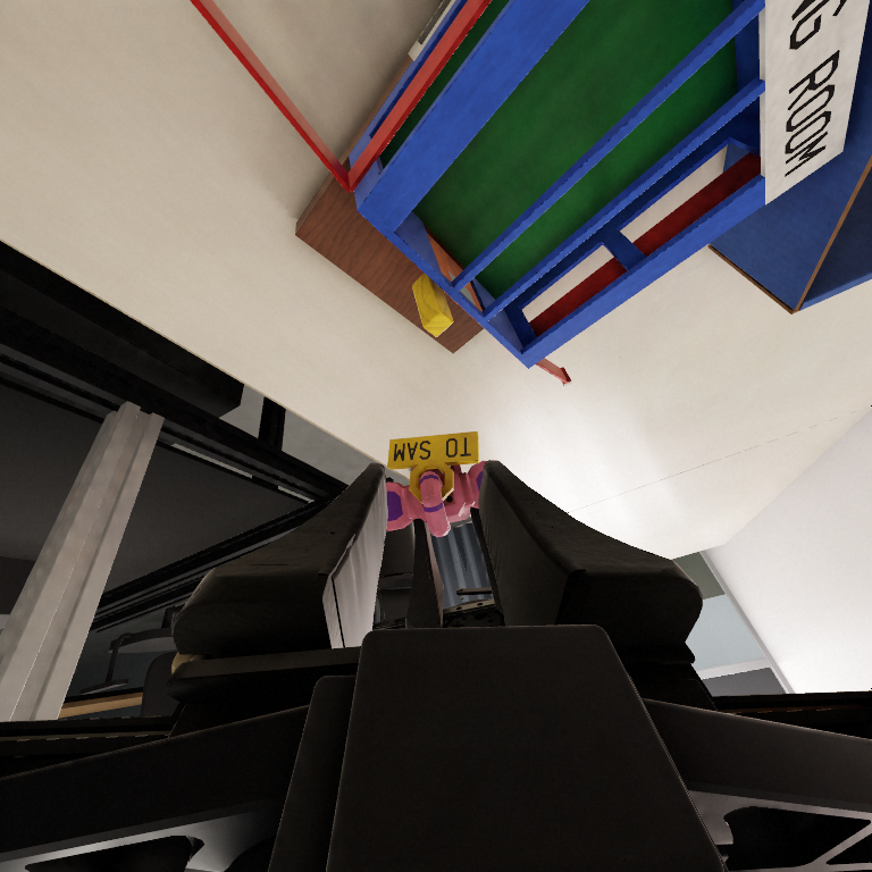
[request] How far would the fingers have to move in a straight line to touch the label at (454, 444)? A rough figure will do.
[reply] About 6 cm.
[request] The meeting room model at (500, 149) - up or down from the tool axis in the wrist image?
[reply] Up.
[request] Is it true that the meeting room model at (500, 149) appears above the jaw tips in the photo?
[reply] Yes.
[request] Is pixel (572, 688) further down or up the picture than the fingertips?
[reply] Down.
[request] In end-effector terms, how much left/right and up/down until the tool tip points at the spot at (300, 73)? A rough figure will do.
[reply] Left: 5 cm / up: 14 cm.
